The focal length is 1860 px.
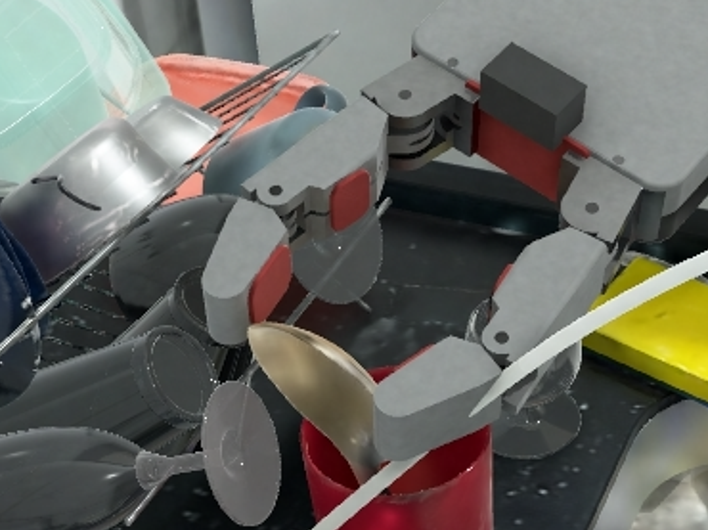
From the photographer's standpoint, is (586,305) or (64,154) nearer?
(586,305)

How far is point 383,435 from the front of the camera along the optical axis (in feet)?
2.413

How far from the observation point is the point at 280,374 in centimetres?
80.6

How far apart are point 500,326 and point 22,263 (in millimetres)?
249

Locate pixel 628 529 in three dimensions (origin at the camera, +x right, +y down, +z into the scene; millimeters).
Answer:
(158, 152, 1068)

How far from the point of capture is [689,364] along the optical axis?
1058 millimetres

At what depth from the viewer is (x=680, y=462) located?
1101 millimetres

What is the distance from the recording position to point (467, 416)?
2.438 feet

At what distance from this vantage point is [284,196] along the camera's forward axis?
785 mm

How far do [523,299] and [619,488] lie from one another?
12.55 inches

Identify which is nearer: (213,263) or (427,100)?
(213,263)

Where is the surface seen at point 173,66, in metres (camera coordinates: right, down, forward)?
(-0.122, -0.134, 1.255)

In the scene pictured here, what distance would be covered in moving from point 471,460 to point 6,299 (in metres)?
0.244

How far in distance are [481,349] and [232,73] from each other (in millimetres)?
544

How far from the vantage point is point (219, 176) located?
1060mm

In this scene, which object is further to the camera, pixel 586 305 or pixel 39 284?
pixel 39 284

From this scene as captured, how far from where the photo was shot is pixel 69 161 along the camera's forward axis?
873 mm
